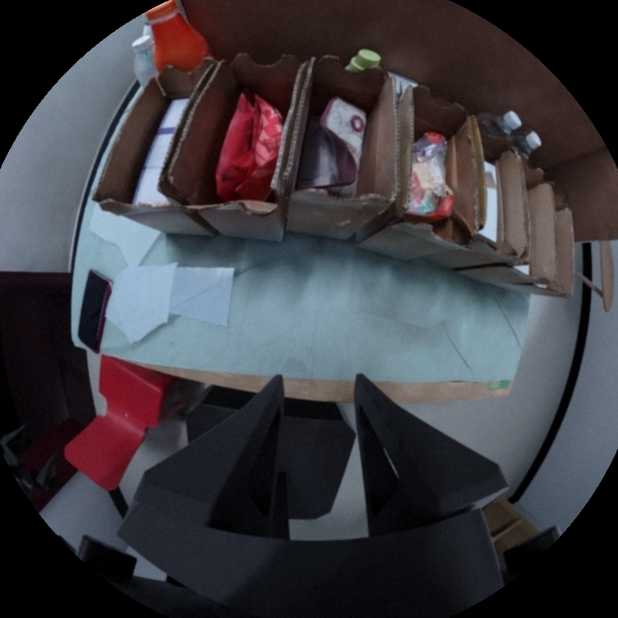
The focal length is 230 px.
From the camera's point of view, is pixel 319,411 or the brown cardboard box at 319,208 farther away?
Pixel 319,411.
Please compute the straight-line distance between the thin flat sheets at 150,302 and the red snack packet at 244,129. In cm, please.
31.3 centimetres.
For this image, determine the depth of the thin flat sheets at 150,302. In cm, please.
33.7 centimetres.
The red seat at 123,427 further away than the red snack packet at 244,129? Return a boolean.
True
